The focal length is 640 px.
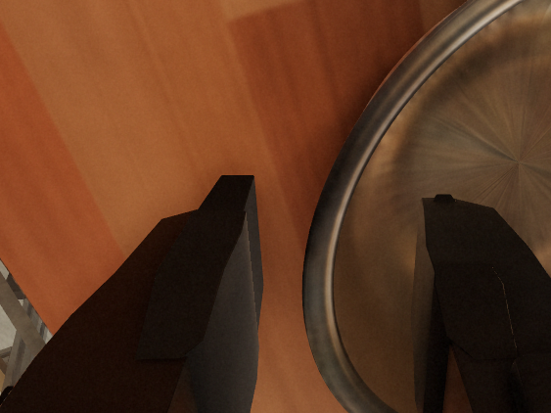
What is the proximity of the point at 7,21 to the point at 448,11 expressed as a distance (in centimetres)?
6.6

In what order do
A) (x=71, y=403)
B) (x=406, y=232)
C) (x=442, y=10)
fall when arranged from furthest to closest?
(x=406, y=232) > (x=442, y=10) > (x=71, y=403)

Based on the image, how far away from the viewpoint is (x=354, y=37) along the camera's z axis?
10.1 cm

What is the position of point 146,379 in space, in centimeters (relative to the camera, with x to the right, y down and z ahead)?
(-1.2, 1.6, 6.2)

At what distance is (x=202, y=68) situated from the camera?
0.099m

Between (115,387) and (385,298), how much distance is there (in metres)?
0.069

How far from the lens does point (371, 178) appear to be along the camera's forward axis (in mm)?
110

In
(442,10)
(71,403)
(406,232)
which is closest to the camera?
(71,403)

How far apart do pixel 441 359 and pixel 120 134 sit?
62 mm

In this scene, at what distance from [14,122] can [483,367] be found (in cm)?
7.6

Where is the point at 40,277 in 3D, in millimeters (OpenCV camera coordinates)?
(-39, 12, 114)

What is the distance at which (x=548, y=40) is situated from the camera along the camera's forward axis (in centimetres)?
10.5

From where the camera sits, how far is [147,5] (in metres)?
0.093

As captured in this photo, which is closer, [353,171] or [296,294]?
[353,171]

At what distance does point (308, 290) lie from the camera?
0.087 meters

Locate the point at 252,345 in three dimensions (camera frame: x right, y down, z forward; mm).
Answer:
(-3, 19, 90)

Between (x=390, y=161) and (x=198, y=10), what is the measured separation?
0.041 metres

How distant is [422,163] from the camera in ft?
0.374

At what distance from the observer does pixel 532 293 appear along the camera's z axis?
0.219ft

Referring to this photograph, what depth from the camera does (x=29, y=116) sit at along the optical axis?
99 mm

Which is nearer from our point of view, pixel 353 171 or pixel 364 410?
pixel 353 171

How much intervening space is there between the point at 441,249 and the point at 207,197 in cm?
3.3
